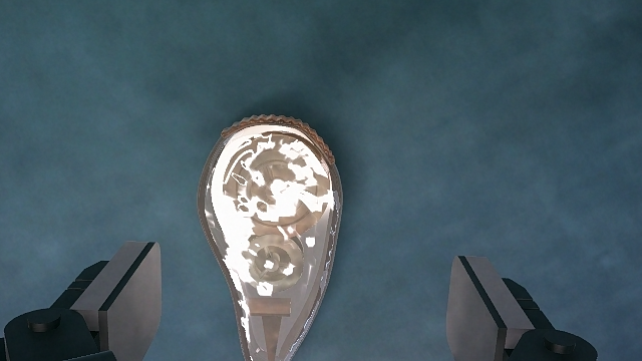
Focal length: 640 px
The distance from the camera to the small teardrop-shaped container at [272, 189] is 0.191 meters.
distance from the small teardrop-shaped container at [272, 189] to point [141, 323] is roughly 0.067 meters
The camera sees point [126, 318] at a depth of 0.124 meters.
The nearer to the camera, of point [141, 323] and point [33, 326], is point [33, 326].
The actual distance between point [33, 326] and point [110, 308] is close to 0.015 meters.
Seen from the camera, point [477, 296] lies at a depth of 0.127 meters.
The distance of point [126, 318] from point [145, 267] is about 0.015 meters.
